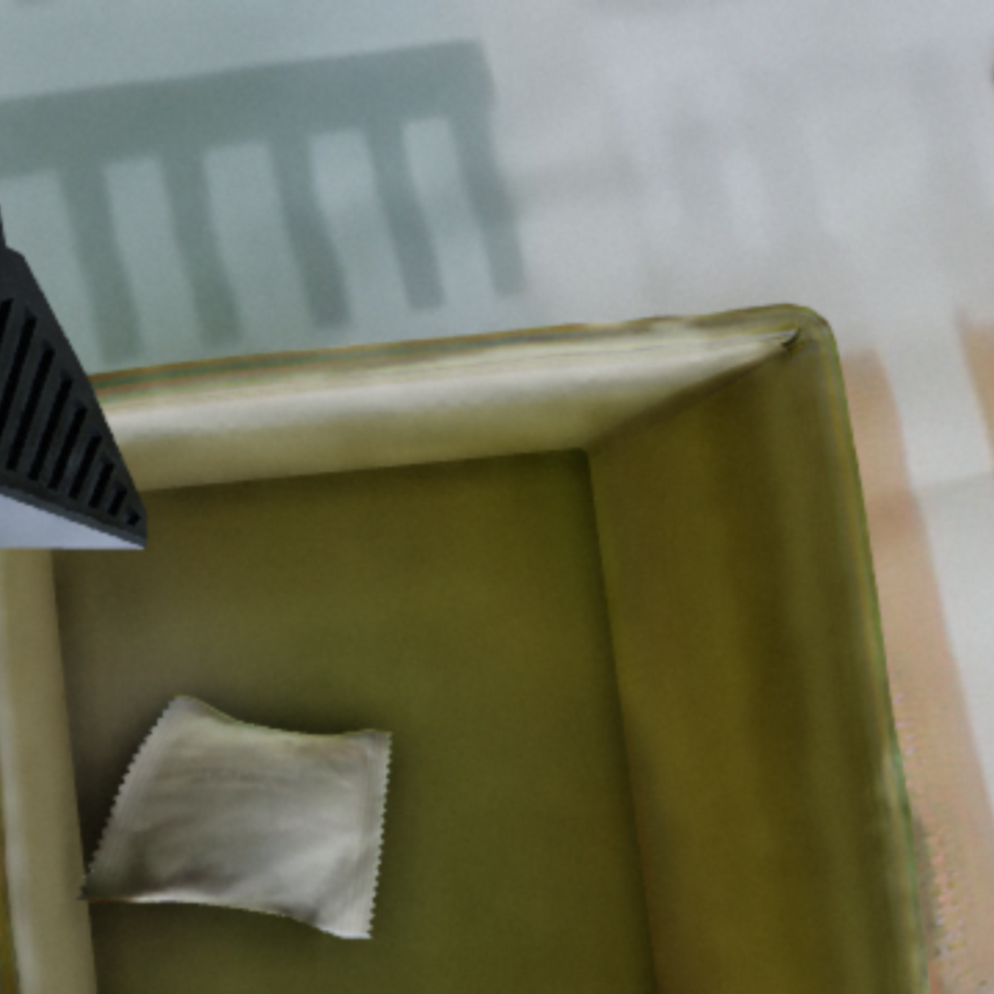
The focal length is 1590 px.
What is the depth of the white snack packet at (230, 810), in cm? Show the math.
True size ≈ 5.9 cm
Edge pixels: (116, 795), (383, 831)
Size in the image = sqrt((383 - 116)^2 + (831 - 795)^2) = 269 px
Distance from the camera = focal length * true size / size in the image = 1590 * 5.9 / 269 = 34.9 cm
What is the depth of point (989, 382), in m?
0.443
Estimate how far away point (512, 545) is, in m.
0.397
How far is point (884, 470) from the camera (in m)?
0.432
